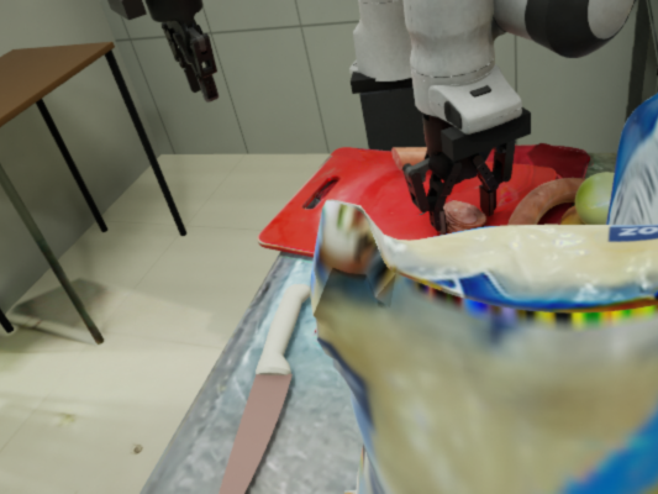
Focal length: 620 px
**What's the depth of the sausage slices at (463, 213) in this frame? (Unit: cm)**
76.9

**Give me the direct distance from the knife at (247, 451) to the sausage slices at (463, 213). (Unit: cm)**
38.3

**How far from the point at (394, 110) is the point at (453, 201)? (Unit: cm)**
46.5

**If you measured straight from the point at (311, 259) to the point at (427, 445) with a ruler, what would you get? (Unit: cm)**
51.7

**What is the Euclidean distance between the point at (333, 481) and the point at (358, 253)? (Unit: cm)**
34.5

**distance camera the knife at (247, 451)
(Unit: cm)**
58.9

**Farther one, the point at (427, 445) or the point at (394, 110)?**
point at (394, 110)

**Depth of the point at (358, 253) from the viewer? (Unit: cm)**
27.8

